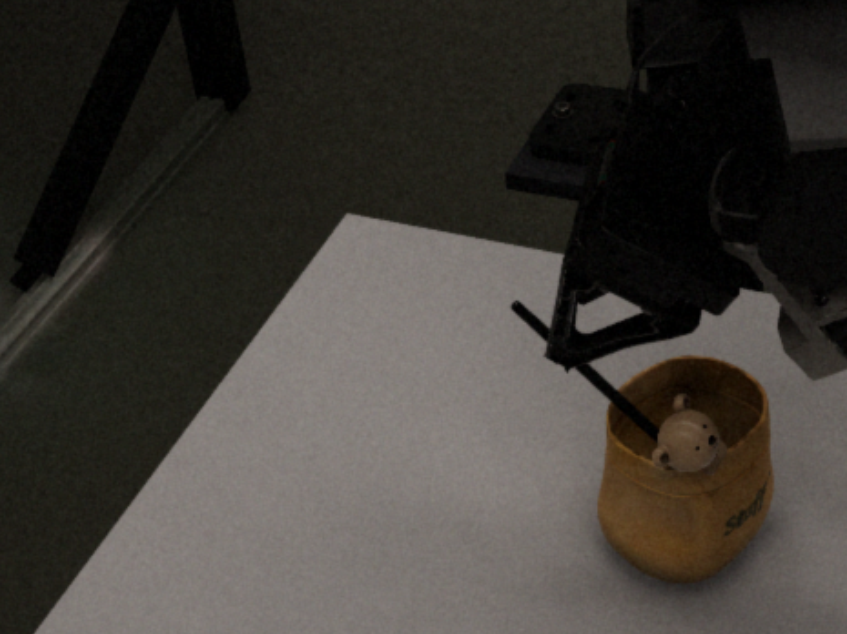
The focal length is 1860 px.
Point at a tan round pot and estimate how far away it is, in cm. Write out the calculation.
Location: (705, 469)
Endpoints: (676, 582), (700, 357)
Span in the image = sqrt((700 - 676)^2 + (582 - 357)^2) = 226 px
Physical span ≈ 10.9 cm
Depth = focal length * physical span / span in the image = 1860 * 10.9 / 226 = 89.7 cm
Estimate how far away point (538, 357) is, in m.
1.032
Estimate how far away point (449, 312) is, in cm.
107.6
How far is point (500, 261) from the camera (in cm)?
110.1
